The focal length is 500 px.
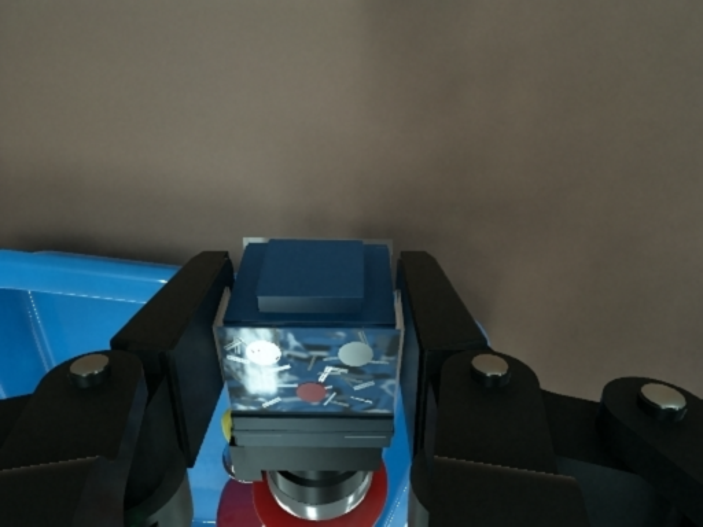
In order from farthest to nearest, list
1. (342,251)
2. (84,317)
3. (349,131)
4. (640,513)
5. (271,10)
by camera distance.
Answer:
(84,317) > (349,131) > (271,10) > (342,251) > (640,513)

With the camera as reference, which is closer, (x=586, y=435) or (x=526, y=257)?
(x=586, y=435)

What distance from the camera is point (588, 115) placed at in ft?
0.67

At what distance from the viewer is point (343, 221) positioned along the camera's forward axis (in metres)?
0.24

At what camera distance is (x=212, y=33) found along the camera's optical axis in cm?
18.5

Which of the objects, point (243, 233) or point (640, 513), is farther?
point (243, 233)

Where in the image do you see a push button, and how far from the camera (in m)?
(321, 361), 0.095 m

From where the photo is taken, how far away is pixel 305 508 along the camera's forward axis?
0.416 feet

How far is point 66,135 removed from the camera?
0.692 feet

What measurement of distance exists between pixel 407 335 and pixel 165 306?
41mm

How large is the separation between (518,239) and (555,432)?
194 mm

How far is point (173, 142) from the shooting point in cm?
21.3

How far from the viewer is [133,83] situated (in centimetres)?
19.7

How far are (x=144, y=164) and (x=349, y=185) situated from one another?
0.294 ft

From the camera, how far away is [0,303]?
249mm

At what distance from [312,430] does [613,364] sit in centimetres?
25.8

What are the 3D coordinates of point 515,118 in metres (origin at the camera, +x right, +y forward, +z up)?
(0.067, 0.205, 0.059)

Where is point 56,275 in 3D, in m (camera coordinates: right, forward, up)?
(-0.123, 0.211, -0.005)
